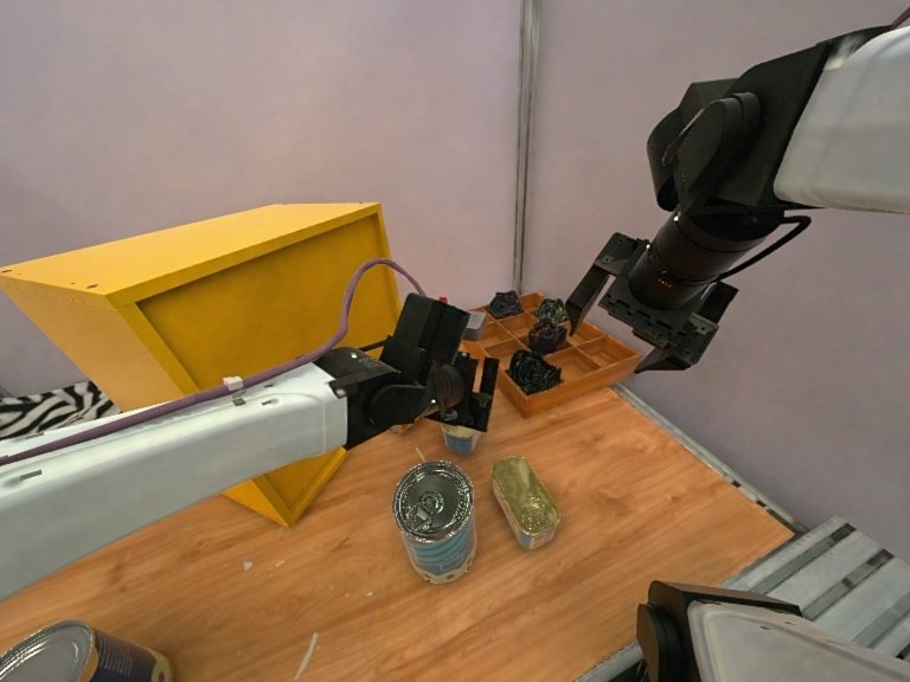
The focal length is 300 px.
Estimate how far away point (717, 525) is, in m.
0.371
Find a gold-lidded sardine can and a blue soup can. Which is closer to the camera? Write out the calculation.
Gold-lidded sardine can: at (532, 499), depth ~ 36.6 cm
Blue soup can: at (446, 516), depth ~ 30.2 cm
Compare the depths: 30.2 < 36.6
Closer: blue soup can
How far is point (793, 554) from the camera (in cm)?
34.1
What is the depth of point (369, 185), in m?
0.663
